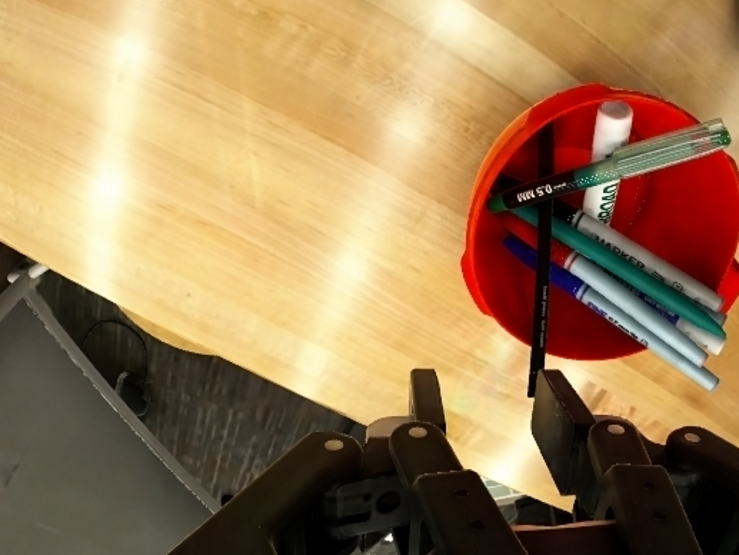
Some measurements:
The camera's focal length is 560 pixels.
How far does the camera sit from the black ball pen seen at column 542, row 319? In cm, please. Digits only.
26.2

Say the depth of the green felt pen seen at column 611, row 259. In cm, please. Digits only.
25.9

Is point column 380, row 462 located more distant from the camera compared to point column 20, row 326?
no

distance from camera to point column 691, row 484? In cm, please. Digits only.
10.6

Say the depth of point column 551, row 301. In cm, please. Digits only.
30.5

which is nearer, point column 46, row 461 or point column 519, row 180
point column 519, row 180

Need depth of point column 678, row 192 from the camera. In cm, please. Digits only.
27.8

